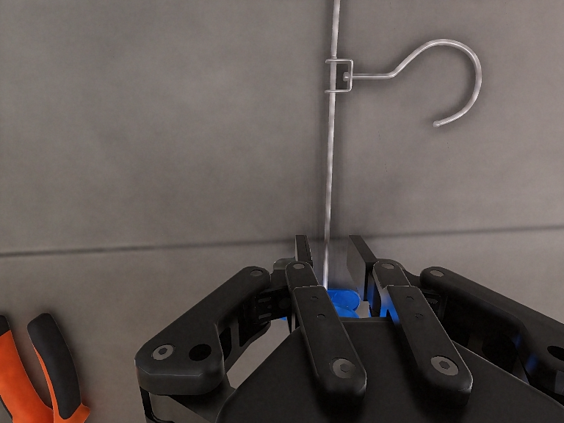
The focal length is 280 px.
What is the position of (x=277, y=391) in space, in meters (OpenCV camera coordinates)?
(-0.001, 0.044, 0.067)

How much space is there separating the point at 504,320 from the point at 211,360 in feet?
0.31

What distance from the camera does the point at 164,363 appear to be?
72 millimetres

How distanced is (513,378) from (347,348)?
43 millimetres

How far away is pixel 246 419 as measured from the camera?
0.06m

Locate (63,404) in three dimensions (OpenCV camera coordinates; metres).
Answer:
(-0.157, 0.139, 0.199)

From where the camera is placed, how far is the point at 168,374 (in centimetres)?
7.0

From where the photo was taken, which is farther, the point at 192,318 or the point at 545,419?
the point at 192,318

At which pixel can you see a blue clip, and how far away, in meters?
(346, 307), 0.166 meters

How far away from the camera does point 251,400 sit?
6.5 centimetres

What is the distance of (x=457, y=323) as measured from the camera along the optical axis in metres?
0.12

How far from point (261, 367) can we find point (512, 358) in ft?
0.30

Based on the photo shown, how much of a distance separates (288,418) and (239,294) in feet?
0.15

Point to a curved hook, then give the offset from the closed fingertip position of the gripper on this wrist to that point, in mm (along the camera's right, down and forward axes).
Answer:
(457, 45), offset (62, -108, -27)

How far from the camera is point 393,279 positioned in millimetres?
111

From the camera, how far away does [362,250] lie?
14.4 cm

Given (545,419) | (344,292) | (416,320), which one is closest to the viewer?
(545,419)

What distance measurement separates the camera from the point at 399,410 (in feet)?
0.21

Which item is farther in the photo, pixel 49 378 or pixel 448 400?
pixel 49 378
